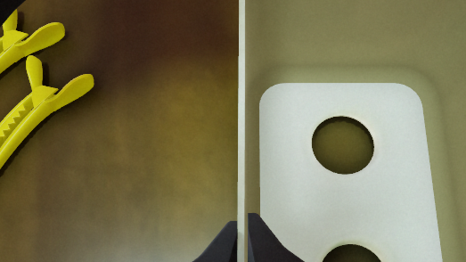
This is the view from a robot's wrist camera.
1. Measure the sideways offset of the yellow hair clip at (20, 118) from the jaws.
About 5.0 inches to the left.
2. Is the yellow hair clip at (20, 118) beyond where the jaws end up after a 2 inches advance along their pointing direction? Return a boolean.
True
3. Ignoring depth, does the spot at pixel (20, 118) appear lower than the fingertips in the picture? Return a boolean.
False.
